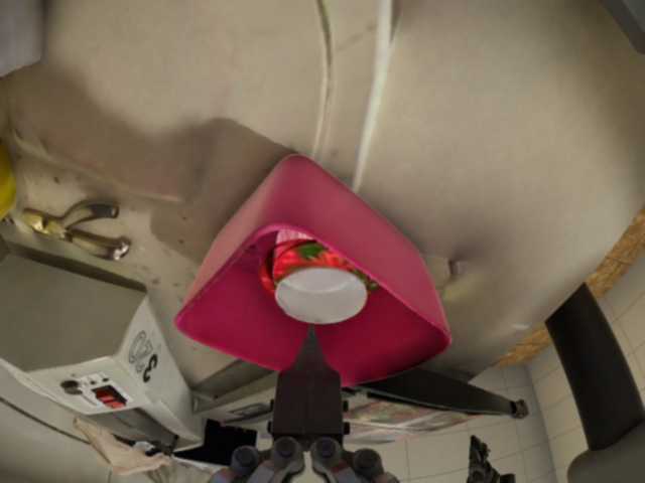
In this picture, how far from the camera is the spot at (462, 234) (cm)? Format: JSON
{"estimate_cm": 17.5}
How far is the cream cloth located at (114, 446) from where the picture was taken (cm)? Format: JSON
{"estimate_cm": 28.8}
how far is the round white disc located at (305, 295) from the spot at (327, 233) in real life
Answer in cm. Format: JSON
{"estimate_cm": 7.3}
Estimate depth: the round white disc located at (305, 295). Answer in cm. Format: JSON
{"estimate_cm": 16.1}
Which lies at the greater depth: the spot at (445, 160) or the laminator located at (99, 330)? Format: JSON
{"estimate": "laminator located at (99, 330)"}
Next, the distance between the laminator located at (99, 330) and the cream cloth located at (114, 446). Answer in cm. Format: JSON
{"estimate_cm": 32.8}
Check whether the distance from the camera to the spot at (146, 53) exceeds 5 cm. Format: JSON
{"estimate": true}
